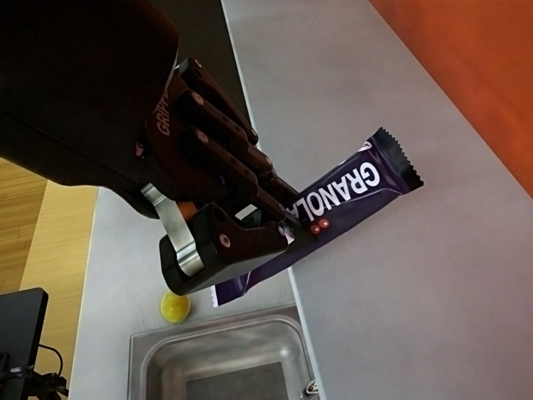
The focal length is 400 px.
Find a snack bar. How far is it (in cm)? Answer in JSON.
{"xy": [363, 196], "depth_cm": 20.8}
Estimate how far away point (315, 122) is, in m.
0.388
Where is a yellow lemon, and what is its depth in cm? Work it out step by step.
Position in the image: (176, 312)
Endpoints: (161, 303), (188, 311)
Size in the image = √((188 - 161)² + (311 - 303)²) = 28 px
Physical size ≈ 5.6 cm
Depth = focal length × physical size / size in the image = 400 × 5.6 / 28 = 80.0 cm
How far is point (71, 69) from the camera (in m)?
0.108
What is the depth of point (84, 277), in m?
1.922
